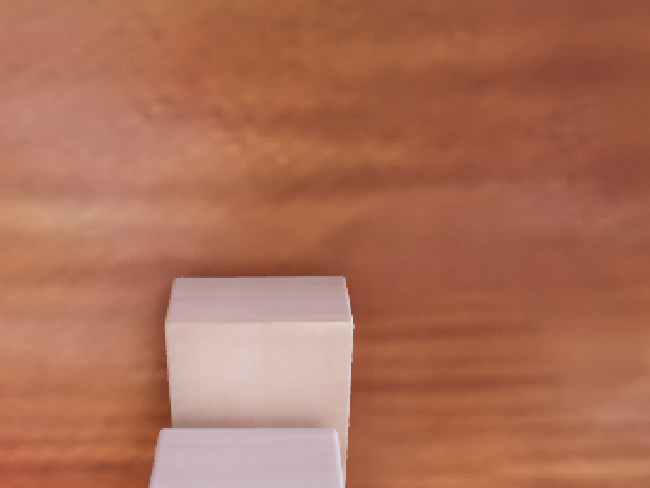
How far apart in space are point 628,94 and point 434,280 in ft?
0.147

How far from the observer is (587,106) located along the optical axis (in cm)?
13.2

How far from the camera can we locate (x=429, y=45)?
0.125 meters

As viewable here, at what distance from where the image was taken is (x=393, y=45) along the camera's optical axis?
12.5cm

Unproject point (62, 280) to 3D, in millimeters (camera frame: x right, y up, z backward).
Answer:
(-47, -7, -140)

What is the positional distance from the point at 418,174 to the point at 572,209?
0.091 feet

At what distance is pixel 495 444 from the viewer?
0.166m

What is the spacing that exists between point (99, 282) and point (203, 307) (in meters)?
0.022

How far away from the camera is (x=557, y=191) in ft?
0.457

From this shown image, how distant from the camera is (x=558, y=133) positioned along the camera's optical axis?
0.440 ft

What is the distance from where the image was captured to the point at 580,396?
0.529 feet

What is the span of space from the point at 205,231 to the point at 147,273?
14 mm

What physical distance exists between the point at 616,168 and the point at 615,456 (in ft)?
0.211

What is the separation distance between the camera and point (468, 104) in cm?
13.0

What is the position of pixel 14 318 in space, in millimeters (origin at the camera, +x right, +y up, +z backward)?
(-57, -14, -144)

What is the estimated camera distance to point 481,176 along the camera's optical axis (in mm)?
137

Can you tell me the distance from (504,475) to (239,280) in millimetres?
71

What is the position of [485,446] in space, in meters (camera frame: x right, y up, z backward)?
(0.032, -0.040, -0.166)
